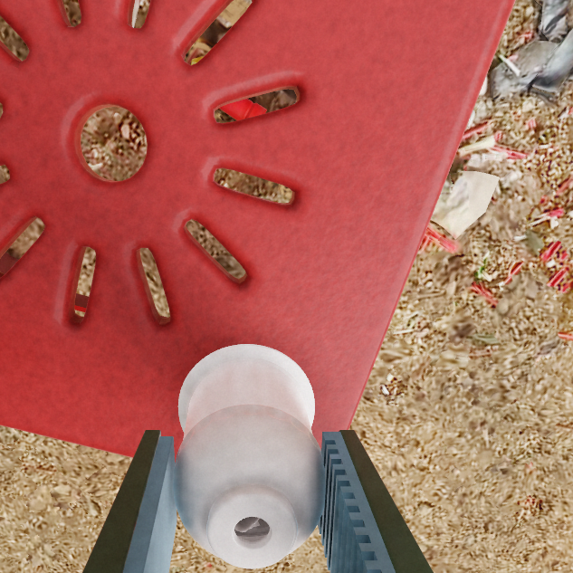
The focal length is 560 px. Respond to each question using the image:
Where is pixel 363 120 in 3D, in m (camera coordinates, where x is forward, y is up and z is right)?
(0.171, 0.047, 0.021)

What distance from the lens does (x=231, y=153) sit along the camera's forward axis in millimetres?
169

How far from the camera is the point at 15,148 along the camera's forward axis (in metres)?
0.162

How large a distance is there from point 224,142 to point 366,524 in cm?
11.7

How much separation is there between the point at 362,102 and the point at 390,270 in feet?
0.164

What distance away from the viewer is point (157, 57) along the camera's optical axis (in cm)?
16.2

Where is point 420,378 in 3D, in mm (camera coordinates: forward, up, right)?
(471, -79, 109)

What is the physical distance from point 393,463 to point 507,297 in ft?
0.550

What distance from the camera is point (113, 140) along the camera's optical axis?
1.335 ft

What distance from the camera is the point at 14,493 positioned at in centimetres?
45.7

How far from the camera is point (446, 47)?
0.169 metres

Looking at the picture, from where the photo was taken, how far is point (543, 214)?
1.478 feet

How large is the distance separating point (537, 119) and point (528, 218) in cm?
7.0

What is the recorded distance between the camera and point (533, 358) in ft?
1.561

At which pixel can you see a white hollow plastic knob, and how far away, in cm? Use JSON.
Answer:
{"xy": [213, 459], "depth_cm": 10.8}
